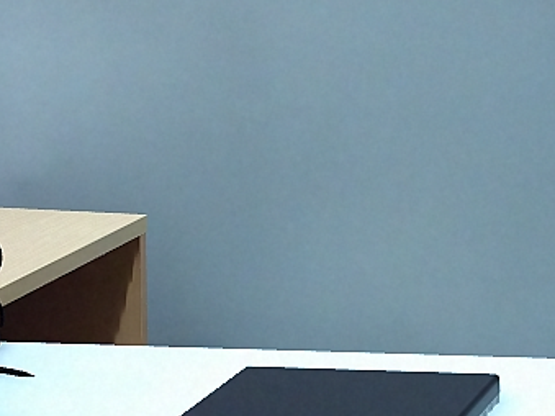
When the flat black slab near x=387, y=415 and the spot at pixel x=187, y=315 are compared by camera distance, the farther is the spot at pixel x=187, y=315.
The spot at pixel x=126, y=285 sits 3.41m from the camera.
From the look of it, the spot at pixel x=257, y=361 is 2.50m from the camera.
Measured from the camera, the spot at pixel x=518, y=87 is 3.79m away.
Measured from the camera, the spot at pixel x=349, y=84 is 3.88m away.
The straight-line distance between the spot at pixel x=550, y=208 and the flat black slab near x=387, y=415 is 1.69m.
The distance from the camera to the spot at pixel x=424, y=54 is 3.83m.
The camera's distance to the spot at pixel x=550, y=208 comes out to 3.81m.
